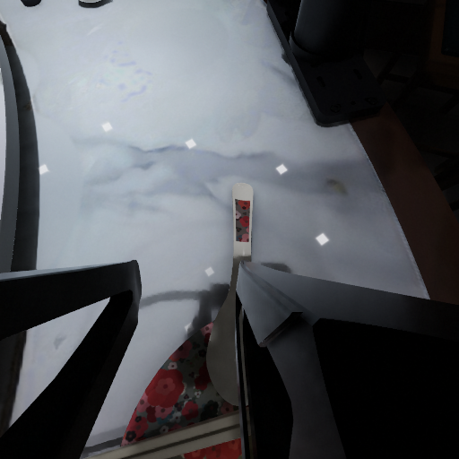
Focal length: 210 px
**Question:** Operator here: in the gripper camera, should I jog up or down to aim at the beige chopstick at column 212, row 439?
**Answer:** down

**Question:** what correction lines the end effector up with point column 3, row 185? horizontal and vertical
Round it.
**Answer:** 17 cm left / 2 cm up

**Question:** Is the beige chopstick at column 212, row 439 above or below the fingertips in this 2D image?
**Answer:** below

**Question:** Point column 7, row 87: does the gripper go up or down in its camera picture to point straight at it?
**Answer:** up

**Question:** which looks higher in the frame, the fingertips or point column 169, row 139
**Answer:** point column 169, row 139

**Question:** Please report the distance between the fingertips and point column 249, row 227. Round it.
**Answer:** 10 cm

